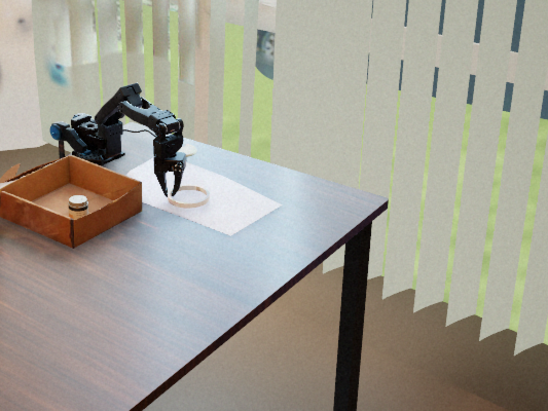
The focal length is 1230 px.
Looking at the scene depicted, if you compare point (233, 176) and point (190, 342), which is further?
point (233, 176)

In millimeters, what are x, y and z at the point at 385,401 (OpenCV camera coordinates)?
(299, 527, 3322)

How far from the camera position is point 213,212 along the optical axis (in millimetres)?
2644

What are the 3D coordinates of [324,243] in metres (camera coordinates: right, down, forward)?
(0.104, 0.077, 2.545)

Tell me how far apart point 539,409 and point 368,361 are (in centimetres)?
48.8

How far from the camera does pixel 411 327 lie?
3651 mm

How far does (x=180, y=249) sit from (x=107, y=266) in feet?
0.524

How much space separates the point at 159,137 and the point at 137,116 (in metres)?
0.081

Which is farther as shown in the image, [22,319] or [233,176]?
[233,176]

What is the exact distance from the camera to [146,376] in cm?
210.6

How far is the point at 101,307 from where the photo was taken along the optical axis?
2294mm

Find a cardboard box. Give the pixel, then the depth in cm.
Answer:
[108,190], 267.3 cm

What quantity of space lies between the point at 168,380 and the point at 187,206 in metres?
0.607

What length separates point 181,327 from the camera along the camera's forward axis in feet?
7.367

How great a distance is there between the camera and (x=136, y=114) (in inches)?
103.76

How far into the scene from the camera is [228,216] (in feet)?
8.628

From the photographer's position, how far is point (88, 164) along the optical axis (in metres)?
2.688

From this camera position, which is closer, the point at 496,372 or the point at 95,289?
the point at 95,289

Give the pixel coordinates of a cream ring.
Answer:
[193,204]
